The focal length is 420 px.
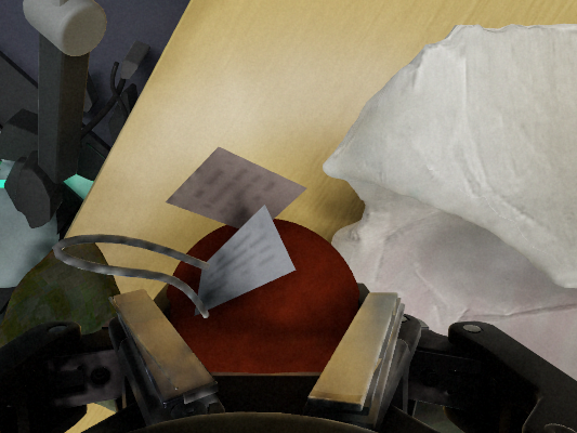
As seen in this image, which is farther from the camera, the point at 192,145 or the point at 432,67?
the point at 192,145

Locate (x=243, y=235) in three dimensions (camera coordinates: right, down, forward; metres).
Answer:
(-0.013, 0.005, 0.121)

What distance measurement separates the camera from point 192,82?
0.307 meters

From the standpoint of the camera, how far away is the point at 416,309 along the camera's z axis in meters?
0.287

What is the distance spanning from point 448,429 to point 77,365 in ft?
0.383

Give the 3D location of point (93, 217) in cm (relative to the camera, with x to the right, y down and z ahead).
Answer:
(-15.4, 0.0, 32.4)

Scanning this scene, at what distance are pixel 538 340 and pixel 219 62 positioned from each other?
293 millimetres

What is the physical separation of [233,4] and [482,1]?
16.8cm

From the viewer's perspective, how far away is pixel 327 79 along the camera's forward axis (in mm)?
295

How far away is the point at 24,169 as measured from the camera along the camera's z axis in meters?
0.332

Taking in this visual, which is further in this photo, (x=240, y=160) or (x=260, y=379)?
(x=240, y=160)

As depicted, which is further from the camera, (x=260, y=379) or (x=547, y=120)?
(x=547, y=120)

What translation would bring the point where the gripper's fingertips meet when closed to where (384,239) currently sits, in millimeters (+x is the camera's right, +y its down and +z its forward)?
(68, -21, 88)

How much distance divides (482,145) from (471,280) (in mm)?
152

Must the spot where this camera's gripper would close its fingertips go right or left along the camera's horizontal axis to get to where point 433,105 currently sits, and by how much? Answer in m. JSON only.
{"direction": "right", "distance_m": 0.061}

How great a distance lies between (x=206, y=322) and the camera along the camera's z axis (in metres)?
0.128

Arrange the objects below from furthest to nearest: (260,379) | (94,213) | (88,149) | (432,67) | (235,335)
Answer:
(88,149), (94,213), (432,67), (235,335), (260,379)

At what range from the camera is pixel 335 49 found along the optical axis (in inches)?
11.54

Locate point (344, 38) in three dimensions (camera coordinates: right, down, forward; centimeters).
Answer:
(3.9, -12.3, 29.2)

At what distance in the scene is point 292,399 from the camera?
0.286 ft

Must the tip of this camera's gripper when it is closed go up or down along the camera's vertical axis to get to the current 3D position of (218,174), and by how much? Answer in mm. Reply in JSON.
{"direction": "up", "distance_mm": 49}

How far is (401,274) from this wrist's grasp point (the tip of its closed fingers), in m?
0.135

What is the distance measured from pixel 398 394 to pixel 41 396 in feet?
0.323

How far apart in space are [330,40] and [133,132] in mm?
160

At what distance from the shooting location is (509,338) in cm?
11.3

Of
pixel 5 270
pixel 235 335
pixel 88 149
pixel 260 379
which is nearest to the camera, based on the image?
pixel 260 379

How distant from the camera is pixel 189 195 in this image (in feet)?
0.442
